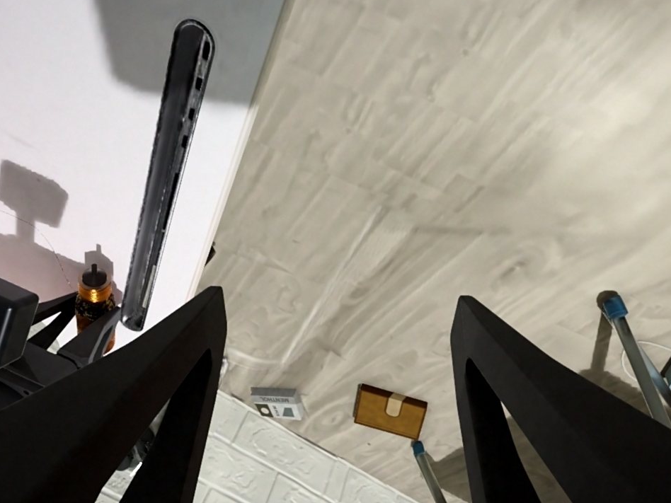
### Estimate how far from the lens the brown wallet located at (x=398, y=411) is. In centimetres, please. Just the number.
82.2

### How far does the camera sit from the cigarette pack located at (x=278, y=402)? In centimetres, please. Just the number.
88.7

### What's the distance from my viewpoint to the spot at (x=480, y=357)? In centimetres, please. Just the number.
9.6

### Depth estimate for the spot at (x=81, y=409), please. In centimetres, please. Just the number.
6.2

### am i right that the spot at (x=21, y=363) is further from camera than the spot at (x=128, y=349)
Yes

### In this image, which is closer: the spot at (x=3, y=330) or the spot at (x=200, y=371)?
spot at (x=200, y=371)

### Depth reading at the spot at (x=24, y=338)? In centimetres, please. Just the number.
27.1

### The spot at (x=200, y=371) and the cigarette pack located at (x=278, y=402): distance? In centimetres, please. Just the number.
82.4

